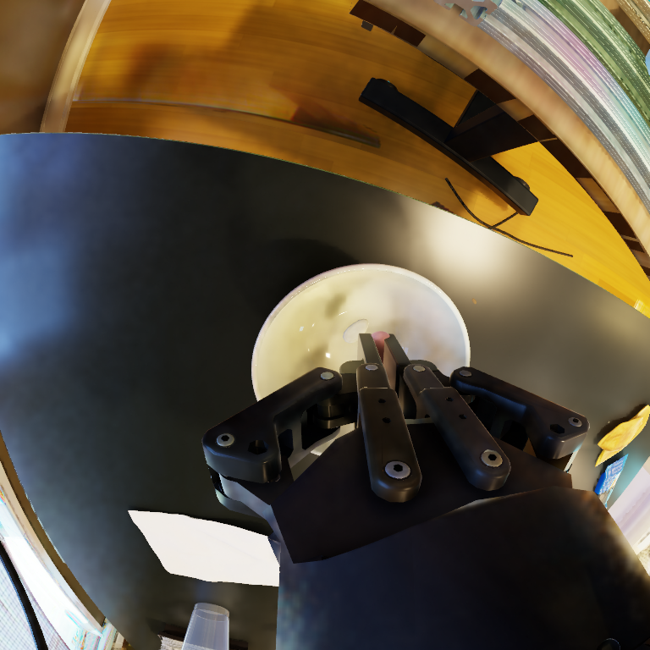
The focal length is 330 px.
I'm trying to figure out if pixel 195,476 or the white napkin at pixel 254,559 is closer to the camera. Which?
pixel 195,476
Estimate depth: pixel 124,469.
27cm
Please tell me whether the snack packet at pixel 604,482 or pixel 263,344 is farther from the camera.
the snack packet at pixel 604,482
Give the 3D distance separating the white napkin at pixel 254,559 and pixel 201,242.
36cm
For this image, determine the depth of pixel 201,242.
20cm
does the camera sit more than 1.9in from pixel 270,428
yes
